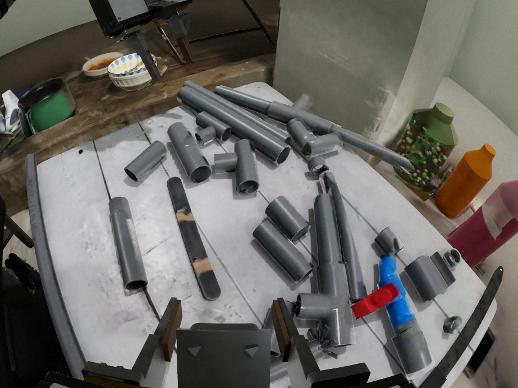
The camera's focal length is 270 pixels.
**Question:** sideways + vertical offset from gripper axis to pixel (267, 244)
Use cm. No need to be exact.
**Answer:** 4 centimetres to the right; 0 centimetres up

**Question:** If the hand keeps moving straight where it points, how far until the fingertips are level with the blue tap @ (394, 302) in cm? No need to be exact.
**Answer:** 6 centimetres

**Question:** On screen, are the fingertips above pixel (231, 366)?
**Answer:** yes

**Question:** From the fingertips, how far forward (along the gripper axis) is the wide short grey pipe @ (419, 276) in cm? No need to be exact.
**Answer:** 7 centimetres

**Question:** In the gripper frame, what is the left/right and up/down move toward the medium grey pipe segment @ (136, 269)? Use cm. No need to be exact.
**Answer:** 10 centimetres to the left; 2 centimetres down

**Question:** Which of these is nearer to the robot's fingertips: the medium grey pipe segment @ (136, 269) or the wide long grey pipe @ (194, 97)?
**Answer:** the medium grey pipe segment

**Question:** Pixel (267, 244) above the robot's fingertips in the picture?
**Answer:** yes

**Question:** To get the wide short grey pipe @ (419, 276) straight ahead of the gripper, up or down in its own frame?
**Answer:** down

